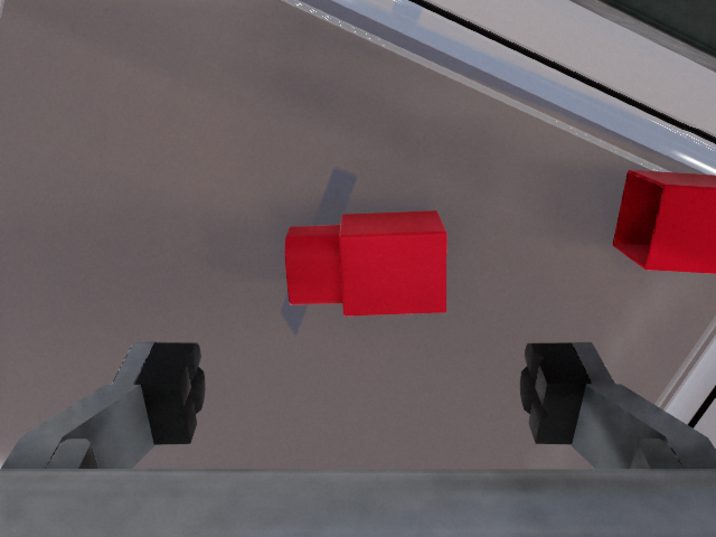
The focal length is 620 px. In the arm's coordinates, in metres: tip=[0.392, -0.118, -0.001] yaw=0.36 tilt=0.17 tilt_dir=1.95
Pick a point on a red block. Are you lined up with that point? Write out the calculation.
Red block: at (327, 266)
Spot straight below the gripper: (362, 260)
Gap right in the image ≈ -0.012 m
Gap up in the image ≈ -0.003 m
Image right, in the arm's axes = (cos(yaw), sin(yaw)) = (cos(0.36), sin(0.36)) = (0.936, 0.352)
Image up, in the arm's axes = (-sin(yaw), cos(yaw)) = (-0.352, 0.936)
Move = gap right · image right + gap up · image up = -0.012 · (0.936, 0.352) + (-0.003) · (-0.352, 0.936) = (-0.010, -0.007) m
Target = tip + move = (0.392, -0.118) + (-0.010, -0.007) = (0.382, -0.125) m
Distance to move = √((-0.010)² + (-0.007)²) = 0.012 m
Lined up (within 0.02 m)? 0.012 < 0.02, so yes
